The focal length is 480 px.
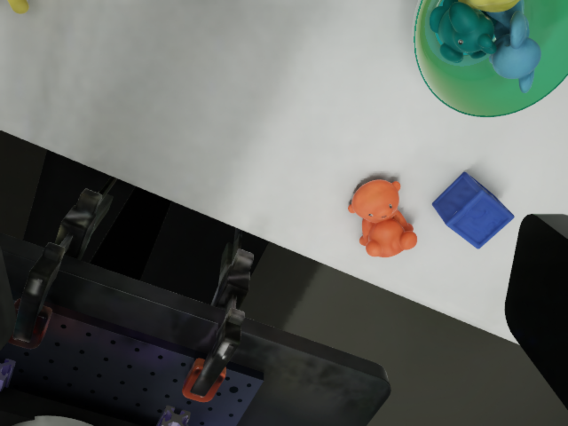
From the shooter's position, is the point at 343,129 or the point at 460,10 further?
the point at 343,129

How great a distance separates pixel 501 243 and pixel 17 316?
0.54 m

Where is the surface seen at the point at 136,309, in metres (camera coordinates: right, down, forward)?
(-0.151, 0.099, 0.494)

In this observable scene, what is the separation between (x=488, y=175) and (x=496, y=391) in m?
1.28

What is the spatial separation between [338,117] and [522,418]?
1.56 metres

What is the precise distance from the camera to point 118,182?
983 mm

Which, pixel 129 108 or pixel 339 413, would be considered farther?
pixel 339 413

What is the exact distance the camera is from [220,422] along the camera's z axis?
55.5cm

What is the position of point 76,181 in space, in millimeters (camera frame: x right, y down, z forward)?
(-420, -64, 979)

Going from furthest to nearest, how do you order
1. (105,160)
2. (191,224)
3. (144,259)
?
(191,224) → (144,259) → (105,160)

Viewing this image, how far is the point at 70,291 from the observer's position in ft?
1.58

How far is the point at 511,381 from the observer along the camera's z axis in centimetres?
155.7

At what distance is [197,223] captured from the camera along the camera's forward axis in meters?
1.03

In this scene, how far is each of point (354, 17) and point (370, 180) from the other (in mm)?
178

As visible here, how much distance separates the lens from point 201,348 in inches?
20.49

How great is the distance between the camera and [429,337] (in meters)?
1.46

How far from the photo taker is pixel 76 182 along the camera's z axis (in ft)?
3.21
